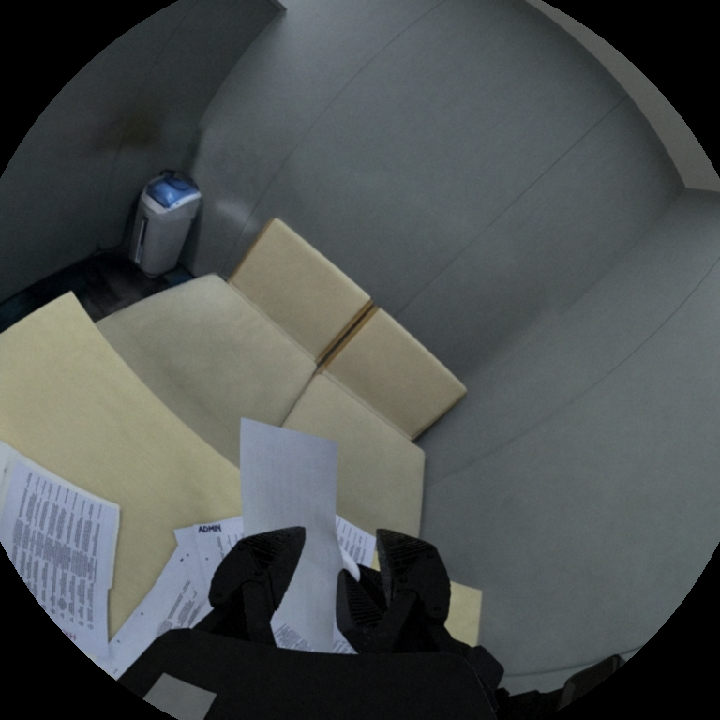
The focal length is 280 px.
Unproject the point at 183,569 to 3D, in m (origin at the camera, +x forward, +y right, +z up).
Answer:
(0.284, -0.277, -0.328)

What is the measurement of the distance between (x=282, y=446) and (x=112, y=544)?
0.354 meters

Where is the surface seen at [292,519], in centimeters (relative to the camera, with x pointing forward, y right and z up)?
(24.2, -6.8, -16.1)

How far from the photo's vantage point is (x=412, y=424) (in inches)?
62.29

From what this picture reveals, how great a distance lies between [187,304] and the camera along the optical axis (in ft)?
3.330

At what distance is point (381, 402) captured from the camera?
1.547m

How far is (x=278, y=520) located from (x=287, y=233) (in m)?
1.365

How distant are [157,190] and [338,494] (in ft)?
6.143

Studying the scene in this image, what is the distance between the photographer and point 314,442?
0.228 m

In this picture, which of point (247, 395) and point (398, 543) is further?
point (247, 395)

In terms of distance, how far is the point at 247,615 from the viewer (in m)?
0.062

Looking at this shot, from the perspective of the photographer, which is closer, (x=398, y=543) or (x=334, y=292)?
(x=398, y=543)

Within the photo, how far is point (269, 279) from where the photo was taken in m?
1.392

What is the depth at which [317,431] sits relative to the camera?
3.529 feet

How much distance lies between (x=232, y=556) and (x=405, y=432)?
1.580 m

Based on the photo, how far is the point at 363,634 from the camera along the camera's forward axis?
0.127 m

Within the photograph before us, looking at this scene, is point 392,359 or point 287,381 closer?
point 287,381
